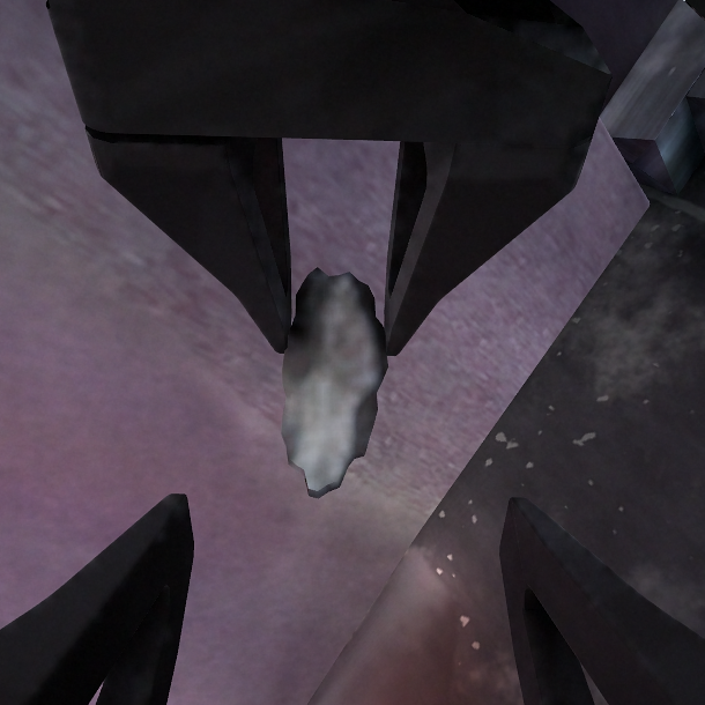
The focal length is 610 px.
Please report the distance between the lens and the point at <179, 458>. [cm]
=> 29.3
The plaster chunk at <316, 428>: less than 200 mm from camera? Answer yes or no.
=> yes
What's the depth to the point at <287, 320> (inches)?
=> 5.9
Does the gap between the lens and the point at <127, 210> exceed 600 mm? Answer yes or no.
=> no
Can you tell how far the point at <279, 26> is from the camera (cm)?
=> 7.4
